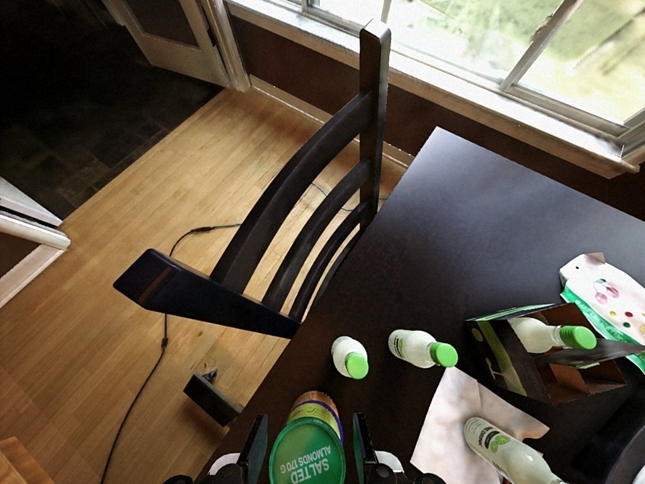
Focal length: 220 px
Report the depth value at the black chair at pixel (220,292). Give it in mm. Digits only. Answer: 211
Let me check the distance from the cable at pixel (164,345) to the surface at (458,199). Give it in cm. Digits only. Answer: 136.7
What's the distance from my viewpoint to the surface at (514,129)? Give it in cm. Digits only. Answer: 94.9
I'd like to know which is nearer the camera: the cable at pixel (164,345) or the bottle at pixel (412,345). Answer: bottle
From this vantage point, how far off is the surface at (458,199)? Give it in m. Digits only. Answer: 0.517
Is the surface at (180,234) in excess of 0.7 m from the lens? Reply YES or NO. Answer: YES
